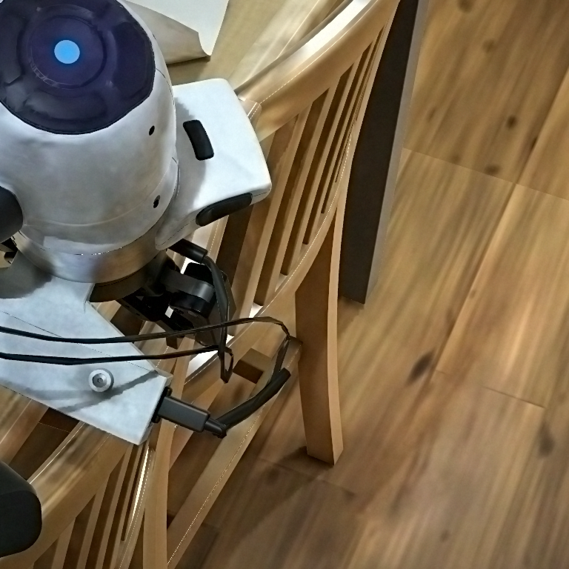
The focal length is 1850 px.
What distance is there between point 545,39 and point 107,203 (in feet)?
6.950

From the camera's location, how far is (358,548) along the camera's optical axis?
7.034 feet

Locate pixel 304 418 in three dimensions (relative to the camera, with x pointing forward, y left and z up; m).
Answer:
(2.191, -0.023, -0.160)

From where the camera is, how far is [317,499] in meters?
2.188

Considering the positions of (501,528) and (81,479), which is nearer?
(81,479)

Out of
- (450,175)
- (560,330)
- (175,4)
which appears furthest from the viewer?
(450,175)

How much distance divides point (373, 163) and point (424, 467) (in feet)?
1.226

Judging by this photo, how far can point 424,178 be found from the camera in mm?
2596

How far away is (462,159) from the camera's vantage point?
2.630 meters

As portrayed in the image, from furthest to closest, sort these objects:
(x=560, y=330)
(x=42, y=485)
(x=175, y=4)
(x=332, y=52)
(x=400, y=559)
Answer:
(x=560, y=330) > (x=400, y=559) > (x=175, y=4) > (x=332, y=52) > (x=42, y=485)

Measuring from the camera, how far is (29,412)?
1253mm

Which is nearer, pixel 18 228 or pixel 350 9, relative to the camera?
pixel 18 228

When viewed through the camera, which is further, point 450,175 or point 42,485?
point 450,175

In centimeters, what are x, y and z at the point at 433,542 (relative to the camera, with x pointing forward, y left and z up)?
(216.0, -17.5, -30.2)

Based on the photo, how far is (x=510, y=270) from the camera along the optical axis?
2483 mm

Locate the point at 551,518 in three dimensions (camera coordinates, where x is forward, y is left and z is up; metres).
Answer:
(2.199, -0.318, -0.279)

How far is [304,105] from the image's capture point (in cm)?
140.0

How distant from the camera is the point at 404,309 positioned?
241.6 cm

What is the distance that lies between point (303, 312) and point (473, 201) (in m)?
0.579

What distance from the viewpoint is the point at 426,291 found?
96.16 inches

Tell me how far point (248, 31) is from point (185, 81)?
3.38 inches

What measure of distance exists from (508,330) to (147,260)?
1546mm

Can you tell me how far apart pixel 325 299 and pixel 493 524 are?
366mm
